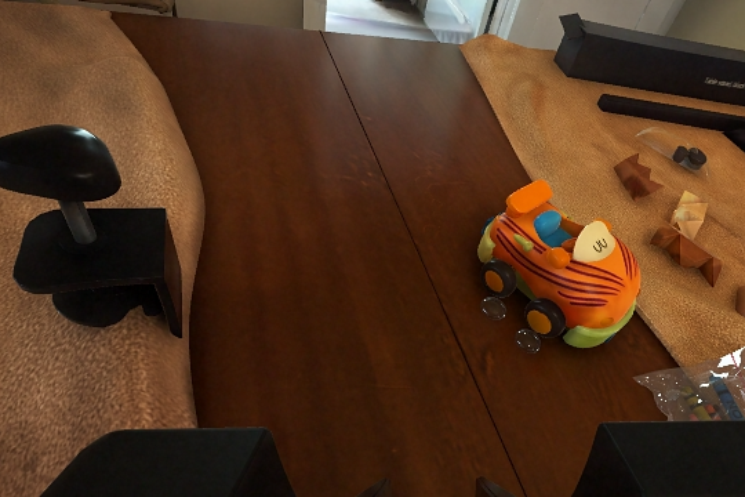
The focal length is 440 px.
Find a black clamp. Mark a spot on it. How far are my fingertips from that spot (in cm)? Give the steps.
Where the fingertips would meet: pixel (433, 488), depth ~ 14.7 cm
Black clamp: pixel (111, 261), depth ~ 19.6 cm
Forward = object depth - fingertip depth = 19.6 - 14.7 = 4.9 cm
Right of the fingertips ~ -14.5 cm
Down from the fingertips ~ -7.5 cm
Total distance = sqrt(forward**2 + right**2 + down**2) = sqrt(4.9**2 + (-14.5)**2 + (-7.5)**2) = 17.0 cm
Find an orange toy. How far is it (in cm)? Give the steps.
Position in the image: (589, 283)
Edge pixels: (499, 214), (624, 324)
Apparent size = sqrt((624 - 499)**2 + (324 - 214)**2) = 167 px
Physical size ~ 11.8 cm
Depth = focal length * physical size / apparent size = 440 * 11.8 / 167 = 31.1 cm
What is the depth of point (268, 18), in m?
1.731
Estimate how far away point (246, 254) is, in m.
0.307
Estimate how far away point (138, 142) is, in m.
0.311
